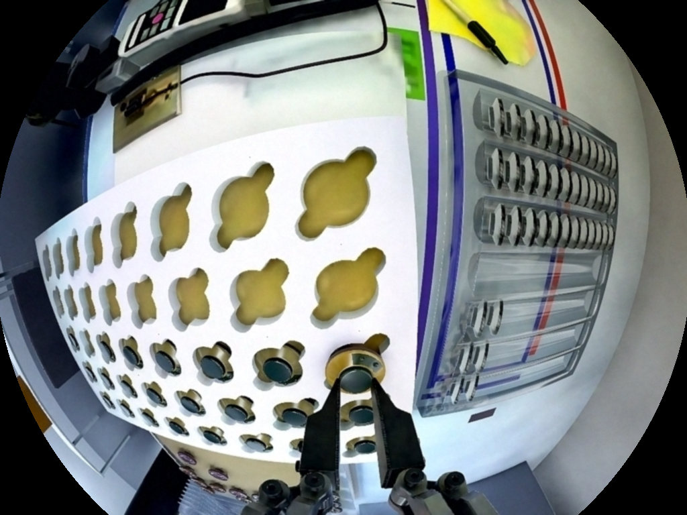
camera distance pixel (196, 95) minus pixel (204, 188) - 0.046 m.
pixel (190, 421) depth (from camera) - 0.150 m.
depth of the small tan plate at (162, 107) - 0.145 m.
